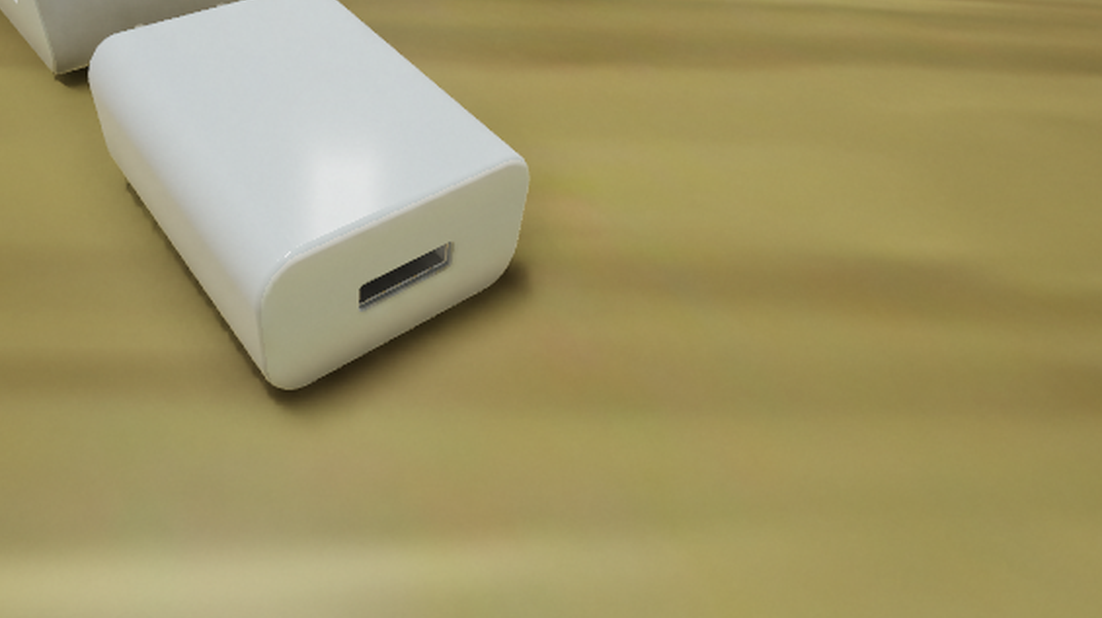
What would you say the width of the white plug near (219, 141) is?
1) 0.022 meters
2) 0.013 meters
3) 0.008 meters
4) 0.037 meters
4)
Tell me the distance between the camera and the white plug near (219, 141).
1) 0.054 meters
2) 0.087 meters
2)
